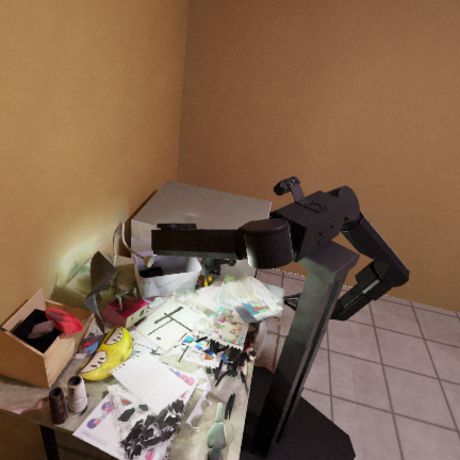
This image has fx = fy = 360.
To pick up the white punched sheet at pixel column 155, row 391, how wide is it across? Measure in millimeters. 128
